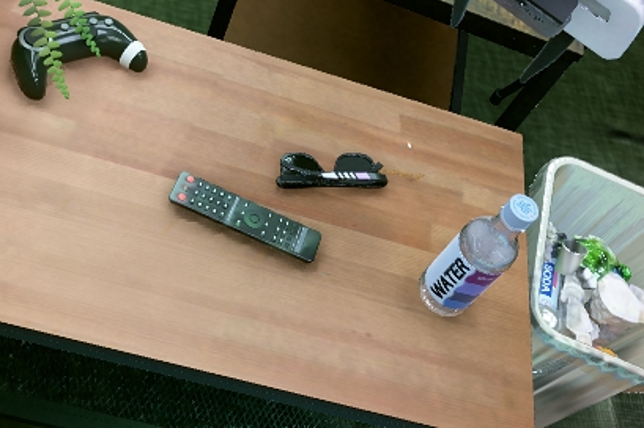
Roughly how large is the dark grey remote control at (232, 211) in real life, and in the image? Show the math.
Actual size ~ 17.8 cm
Edges: (174, 185), (317, 250)
Size in the image = sqrt((317 - 174)**2 + (250 - 185)**2) = 157 px
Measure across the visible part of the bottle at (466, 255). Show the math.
Actual size ~ 6.1 cm
Edges: (451, 240), (492, 281)
Size in the image = sqrt((492 - 451)**2 + (281 - 240)**2) = 58 px
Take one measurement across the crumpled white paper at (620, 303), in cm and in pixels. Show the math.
Actual size ~ 7.1 cm
Edges: (620, 278), (620, 326)
Size in the image = 326 - 278 = 48 px
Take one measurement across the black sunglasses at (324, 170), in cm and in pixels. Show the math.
Actual size ~ 12.5 cm
Edges: (280, 170), (379, 170)
Size in the image = 379 - 280 = 99 px
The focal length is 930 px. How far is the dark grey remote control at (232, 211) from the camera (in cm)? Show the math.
Distance = focal length * actual size / size in the image = 930 * 17.8 / 157 = 105.4 cm
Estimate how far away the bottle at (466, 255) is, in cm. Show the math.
Distance = focal length * actual size / size in the image = 930 * 6.1 / 58 = 97.8 cm
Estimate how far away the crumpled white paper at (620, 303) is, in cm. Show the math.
Distance = focal length * actual size / size in the image = 930 * 7.1 / 48 = 137.6 cm
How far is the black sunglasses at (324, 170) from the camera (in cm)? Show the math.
Distance = focal length * actual size / size in the image = 930 * 12.5 / 99 = 117.4 cm
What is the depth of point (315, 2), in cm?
176.2
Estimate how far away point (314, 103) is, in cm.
119.5
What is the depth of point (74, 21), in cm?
97.9
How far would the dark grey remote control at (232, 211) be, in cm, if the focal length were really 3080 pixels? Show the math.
Distance = focal length * actual size / size in the image = 3080 * 17.8 / 157 = 349.2 cm
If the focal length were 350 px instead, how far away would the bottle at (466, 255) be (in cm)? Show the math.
Distance = focal length * actual size / size in the image = 350 * 6.1 / 58 = 36.8 cm
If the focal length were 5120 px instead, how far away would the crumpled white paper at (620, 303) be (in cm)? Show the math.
Distance = focal length * actual size / size in the image = 5120 * 7.1 / 48 = 757.3 cm
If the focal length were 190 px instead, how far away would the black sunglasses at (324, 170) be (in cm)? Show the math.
Distance = focal length * actual size / size in the image = 190 * 12.5 / 99 = 24.0 cm
